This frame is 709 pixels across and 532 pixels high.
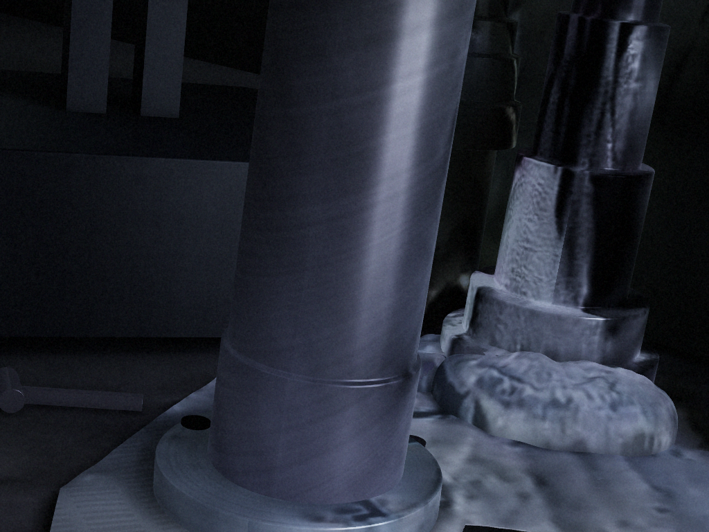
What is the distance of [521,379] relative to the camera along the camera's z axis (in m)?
1.327

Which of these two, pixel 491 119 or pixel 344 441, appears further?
pixel 491 119

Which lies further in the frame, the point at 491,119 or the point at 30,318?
the point at 491,119

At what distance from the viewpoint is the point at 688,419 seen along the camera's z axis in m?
1.461

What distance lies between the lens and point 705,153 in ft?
5.328

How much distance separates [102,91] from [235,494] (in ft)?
2.347

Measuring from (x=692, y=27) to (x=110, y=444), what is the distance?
0.921 m

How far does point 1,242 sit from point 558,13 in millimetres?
652

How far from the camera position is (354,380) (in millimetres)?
1024

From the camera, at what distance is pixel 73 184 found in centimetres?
134.0

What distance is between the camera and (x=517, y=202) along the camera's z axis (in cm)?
140.1

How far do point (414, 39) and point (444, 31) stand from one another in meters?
0.029

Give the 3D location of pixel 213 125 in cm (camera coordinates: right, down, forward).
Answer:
(-18.1, -18.1, 160.3)

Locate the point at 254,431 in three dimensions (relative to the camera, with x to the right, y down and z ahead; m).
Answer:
(-0.083, 0.138, 1.039)

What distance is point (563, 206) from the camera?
4.455 feet

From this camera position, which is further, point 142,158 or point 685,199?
point 685,199

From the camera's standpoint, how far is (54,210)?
134.2cm

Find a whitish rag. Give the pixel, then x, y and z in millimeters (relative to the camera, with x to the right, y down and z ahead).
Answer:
[534,393], at (189, 133, 1309)

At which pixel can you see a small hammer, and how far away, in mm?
(78, 398), 1274 mm
